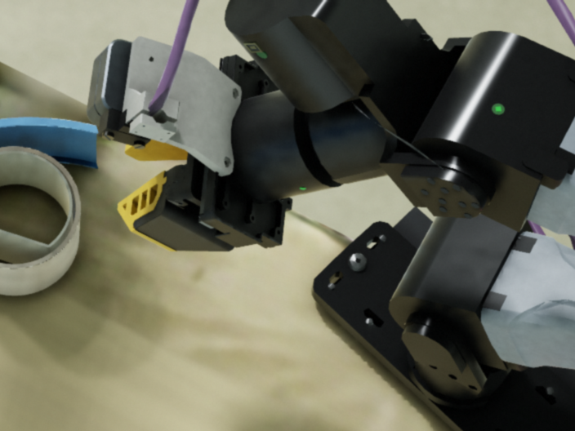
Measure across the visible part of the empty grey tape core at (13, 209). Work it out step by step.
Real span ~ 9.4 cm
Opposite edges: (13, 146), (13, 295)
Span in the image = 295 - 146 = 149 px
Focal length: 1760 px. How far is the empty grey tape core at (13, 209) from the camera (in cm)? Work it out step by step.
Depth = focal length * real span / span in the image = 1760 * 9.4 / 149 = 111.0 cm
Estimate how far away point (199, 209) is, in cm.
96.1
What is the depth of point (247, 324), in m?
1.126
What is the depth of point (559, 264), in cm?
95.9
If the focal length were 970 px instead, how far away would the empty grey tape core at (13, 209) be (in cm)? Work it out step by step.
Depth = focal length * real span / span in the image = 970 * 9.4 / 149 = 61.2 cm
